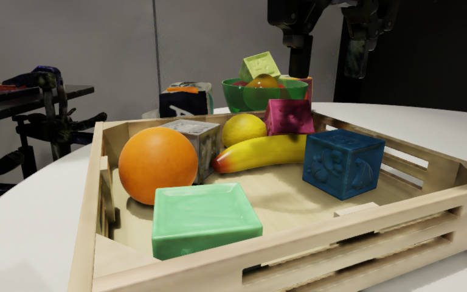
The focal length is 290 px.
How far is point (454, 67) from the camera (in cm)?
106.0
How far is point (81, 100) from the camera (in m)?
1.499
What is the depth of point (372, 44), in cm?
29.2
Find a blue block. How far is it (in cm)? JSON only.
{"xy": [348, 151], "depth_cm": 26.1}
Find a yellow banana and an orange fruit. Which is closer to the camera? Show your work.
Yellow banana: at (295, 151), depth ≈ 34.6 cm
Orange fruit: at (176, 154), depth ≈ 24.1 cm
Depths: 24.1 < 34.6
Closer: orange fruit
